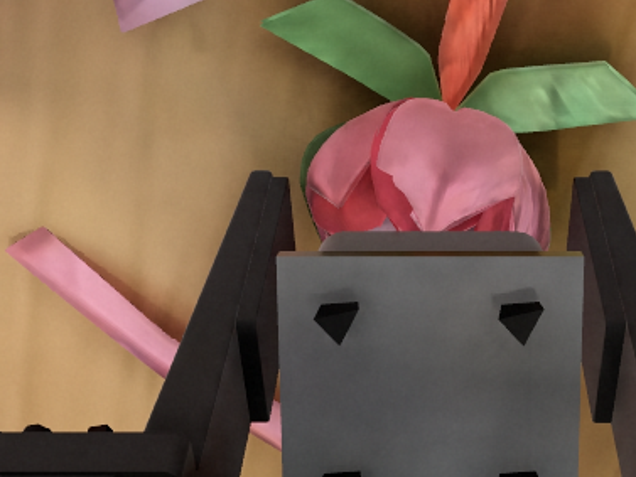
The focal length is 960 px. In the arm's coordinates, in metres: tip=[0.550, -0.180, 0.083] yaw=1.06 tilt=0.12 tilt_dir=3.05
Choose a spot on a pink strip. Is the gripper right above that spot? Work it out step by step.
Pink strip: pixel (61, 273)
Spot straight below the gripper: (432, 210)
Gap right in the image: about -0.084 m
Gap up in the image: about -0.025 m
Image right, in the arm's axes = (cos(yaw), sin(yaw)) = (cos(1.06), sin(1.06)) = (0.489, 0.872)
Image up, in the arm's axes = (-sin(yaw), cos(yaw)) = (-0.872, 0.489)
Move = gap right * image right + gap up * image up = -0.084 * (0.489, 0.872) + (-0.025) * (-0.872, 0.489) = (-0.019, -0.085) m
Target = tip + move = (0.550, -0.180) + (-0.019, -0.085) = (0.531, -0.265) m
Distance to move = sqrt((-0.019)^2 + (-0.085)^2) = 0.087 m
Lined up (within 0.02 m)? 0.087 >= 0.02, so no
